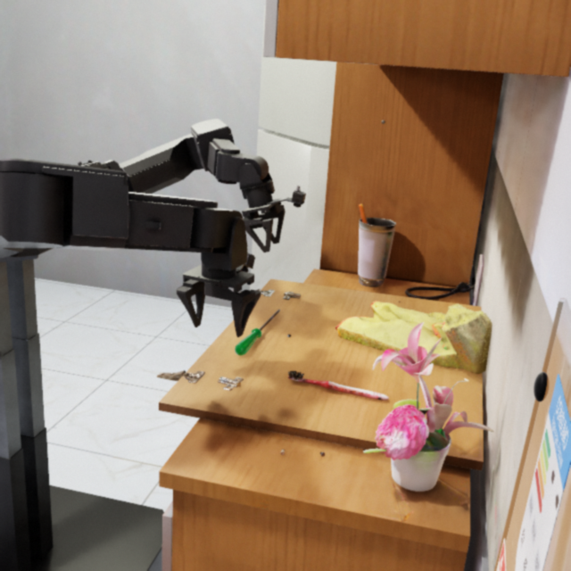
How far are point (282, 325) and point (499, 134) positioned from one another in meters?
0.76

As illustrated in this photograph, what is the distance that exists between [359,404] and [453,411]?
0.15 metres

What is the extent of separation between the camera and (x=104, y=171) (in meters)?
0.90

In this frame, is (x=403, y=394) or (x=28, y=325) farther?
(x=28, y=325)

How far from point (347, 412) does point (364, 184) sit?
865 millimetres

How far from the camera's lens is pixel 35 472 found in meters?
1.60

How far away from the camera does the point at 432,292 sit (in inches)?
69.57

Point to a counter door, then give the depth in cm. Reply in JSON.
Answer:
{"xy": [168, 522], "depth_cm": 97.1}

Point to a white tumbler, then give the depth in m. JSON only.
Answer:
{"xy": [371, 262], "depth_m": 1.739}

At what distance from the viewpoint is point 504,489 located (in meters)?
0.80

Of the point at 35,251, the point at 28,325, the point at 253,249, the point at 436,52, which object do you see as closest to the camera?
the point at 436,52

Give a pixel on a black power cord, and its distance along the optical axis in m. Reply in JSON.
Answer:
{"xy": [463, 286], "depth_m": 1.765}

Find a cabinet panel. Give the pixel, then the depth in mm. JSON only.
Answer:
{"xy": [273, 16], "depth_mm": 725}

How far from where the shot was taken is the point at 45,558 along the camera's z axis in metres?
1.69

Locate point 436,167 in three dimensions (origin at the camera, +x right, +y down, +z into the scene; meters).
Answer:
(0.391, -0.306, 1.743)

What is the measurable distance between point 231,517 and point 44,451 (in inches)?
33.62

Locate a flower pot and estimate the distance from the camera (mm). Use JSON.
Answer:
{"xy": [415, 436], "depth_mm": 878}

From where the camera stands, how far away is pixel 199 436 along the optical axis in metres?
1.03

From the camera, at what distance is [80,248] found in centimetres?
92.6

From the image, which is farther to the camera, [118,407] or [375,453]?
[118,407]

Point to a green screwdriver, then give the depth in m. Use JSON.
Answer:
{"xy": [246, 345], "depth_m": 1.265}

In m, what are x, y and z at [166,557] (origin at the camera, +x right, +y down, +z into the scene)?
(-0.175, 0.399, 0.991)

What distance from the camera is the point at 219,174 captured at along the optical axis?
4.959 feet
